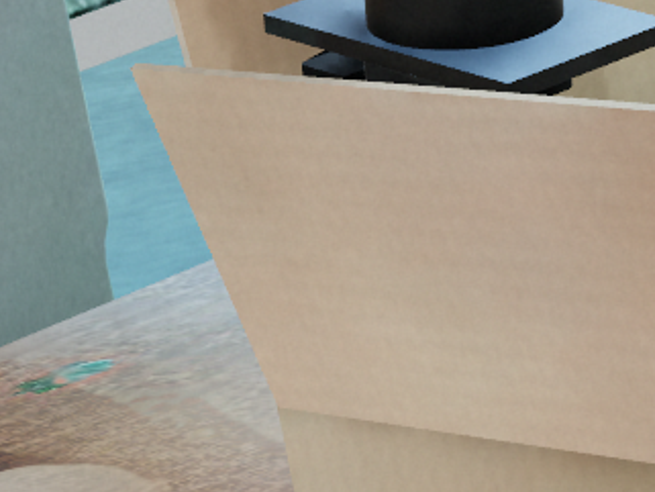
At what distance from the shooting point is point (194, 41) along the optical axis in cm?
151.7

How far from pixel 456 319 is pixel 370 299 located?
34 millimetres

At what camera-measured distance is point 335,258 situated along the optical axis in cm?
146.5

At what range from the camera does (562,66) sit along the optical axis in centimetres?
144.5

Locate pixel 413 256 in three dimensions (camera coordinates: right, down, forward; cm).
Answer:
(2.4, 0.3, 143.8)

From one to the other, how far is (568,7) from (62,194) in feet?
2.54

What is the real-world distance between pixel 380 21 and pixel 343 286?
76 millimetres

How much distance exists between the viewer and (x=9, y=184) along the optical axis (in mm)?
2206

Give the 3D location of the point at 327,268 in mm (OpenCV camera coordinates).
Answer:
(0, 6, 1471)

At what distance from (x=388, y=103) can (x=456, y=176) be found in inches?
1.07

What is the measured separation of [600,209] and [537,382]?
0.269ft

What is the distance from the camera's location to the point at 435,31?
57.49 inches

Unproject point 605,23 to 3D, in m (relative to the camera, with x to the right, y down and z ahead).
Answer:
(0.079, -0.063, 1.473)

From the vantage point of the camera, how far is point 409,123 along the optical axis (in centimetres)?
140.4

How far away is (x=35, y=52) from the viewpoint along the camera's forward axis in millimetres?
2225

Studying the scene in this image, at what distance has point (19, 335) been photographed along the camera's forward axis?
86.99 inches

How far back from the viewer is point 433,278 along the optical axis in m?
1.44

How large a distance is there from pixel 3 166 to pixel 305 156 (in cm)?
76.7
